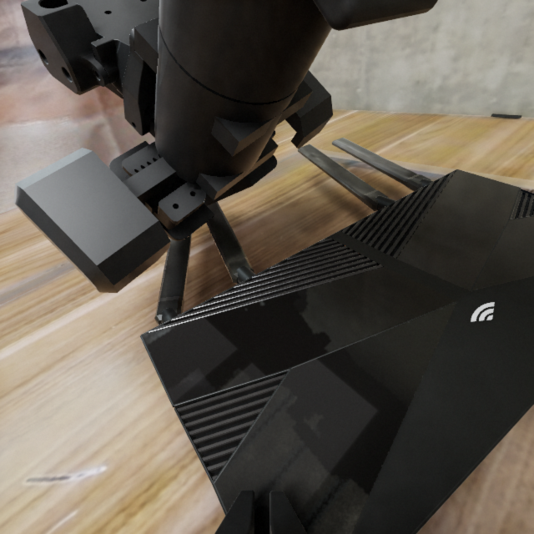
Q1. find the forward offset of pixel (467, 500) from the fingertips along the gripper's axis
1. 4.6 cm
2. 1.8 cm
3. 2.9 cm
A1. 2

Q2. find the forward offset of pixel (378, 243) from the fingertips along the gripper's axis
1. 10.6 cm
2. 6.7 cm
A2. 1

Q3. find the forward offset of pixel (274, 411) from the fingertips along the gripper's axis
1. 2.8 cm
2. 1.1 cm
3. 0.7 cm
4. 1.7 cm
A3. 1

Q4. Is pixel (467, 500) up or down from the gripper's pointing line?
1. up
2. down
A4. 2

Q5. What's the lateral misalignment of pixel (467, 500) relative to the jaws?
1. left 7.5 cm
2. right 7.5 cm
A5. 2

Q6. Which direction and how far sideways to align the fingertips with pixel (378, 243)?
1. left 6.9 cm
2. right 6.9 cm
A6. 2

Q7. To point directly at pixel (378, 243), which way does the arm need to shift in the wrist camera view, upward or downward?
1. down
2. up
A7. 2

